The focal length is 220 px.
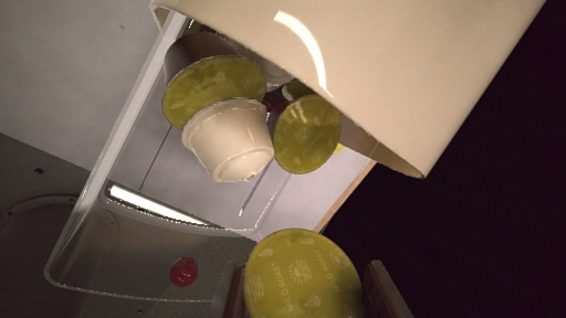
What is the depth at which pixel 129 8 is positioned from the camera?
0.600 feet

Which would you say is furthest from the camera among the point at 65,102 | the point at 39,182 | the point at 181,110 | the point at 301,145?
the point at 39,182

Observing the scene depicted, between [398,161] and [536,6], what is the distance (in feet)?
0.241

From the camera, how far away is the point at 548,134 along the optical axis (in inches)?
31.87

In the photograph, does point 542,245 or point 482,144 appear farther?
point 482,144

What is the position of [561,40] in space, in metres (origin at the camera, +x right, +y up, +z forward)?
(1.303, 0.557, 1.031)

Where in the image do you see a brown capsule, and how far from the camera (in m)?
(217, 78), 0.097 m

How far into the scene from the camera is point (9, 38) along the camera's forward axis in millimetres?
161

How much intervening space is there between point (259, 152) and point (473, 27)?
9.2 centimetres

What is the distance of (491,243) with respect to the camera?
872 millimetres

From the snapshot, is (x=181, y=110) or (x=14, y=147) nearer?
(x=181, y=110)

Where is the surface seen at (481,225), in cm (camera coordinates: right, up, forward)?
(81.2, -27.4, 90.1)

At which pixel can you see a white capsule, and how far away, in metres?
(242, 150), 0.108 metres

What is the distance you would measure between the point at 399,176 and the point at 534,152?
49.9cm

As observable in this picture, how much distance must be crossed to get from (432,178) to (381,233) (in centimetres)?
37.1

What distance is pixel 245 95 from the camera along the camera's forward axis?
116 mm

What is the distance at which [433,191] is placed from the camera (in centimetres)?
103.5

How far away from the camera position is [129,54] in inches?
7.63

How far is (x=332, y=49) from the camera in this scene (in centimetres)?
4.6
